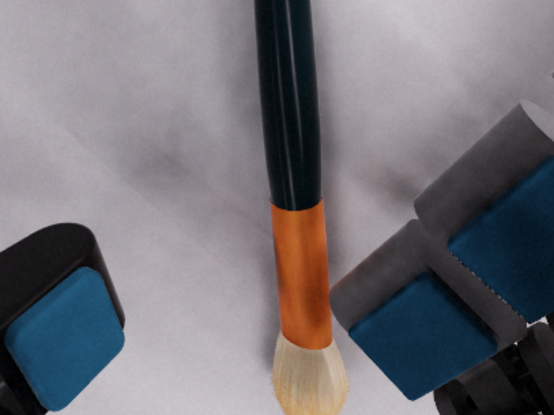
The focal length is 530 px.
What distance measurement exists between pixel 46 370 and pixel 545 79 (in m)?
0.11

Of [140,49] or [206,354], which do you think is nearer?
[140,49]

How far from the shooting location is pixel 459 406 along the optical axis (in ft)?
0.37

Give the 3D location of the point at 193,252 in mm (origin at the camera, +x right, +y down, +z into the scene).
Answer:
(-22, 12, 142)

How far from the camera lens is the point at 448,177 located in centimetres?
9.0

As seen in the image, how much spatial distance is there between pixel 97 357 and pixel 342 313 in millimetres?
49

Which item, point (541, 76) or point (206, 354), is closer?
point (541, 76)

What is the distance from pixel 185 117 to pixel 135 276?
5.3 cm

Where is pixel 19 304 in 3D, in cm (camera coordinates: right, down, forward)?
(-4.1, 1.5, 8.4)

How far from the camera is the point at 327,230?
5.41 inches

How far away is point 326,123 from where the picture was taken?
119mm

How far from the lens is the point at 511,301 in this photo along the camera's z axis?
87 millimetres

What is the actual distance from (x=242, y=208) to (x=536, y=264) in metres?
0.07

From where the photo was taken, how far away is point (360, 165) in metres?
0.13

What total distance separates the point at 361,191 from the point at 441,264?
0.03m

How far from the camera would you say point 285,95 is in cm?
10.2

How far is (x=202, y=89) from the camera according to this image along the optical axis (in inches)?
4.51

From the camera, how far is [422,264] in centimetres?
9.9

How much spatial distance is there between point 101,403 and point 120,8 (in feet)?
0.44

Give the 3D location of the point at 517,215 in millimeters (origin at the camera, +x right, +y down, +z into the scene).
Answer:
(36, 1, 81)
